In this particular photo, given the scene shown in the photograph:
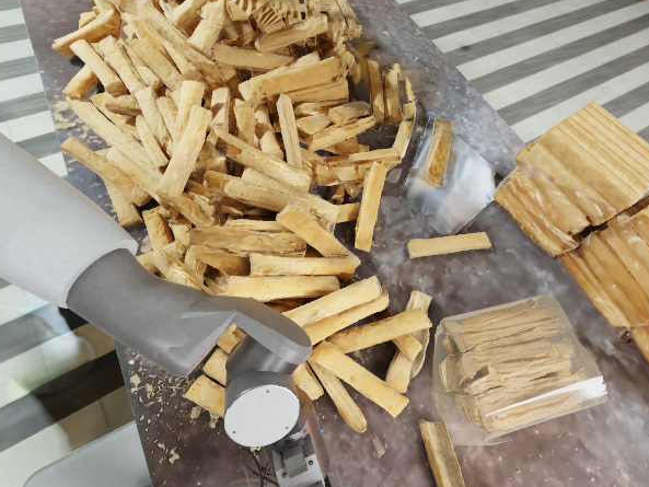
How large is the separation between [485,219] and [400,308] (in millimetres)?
296

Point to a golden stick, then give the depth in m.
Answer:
(436,150), 0.762 m

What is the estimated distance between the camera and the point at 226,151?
0.608 meters

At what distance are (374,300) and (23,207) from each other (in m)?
0.429

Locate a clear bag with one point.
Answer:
(523, 357)

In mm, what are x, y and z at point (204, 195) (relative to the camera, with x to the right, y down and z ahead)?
(-214, -87, 634)

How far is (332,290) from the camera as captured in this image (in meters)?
0.554

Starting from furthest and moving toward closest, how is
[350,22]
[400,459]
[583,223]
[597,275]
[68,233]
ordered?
1. [350,22]
2. [597,275]
3. [583,223]
4. [400,459]
5. [68,233]

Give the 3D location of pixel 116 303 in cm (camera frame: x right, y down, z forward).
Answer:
(-16.3, 4.8, 28.4)

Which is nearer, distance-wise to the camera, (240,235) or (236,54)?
(240,235)

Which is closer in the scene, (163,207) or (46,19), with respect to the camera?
(163,207)

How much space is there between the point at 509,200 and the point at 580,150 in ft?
0.607

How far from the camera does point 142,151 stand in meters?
0.665

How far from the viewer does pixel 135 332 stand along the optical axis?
282mm

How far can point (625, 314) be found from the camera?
579 mm

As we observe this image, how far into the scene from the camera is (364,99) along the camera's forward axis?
86.5 cm

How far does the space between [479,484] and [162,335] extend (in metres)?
0.529

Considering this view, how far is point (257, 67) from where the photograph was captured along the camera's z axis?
72.0 centimetres

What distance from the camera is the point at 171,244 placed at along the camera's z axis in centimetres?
61.7
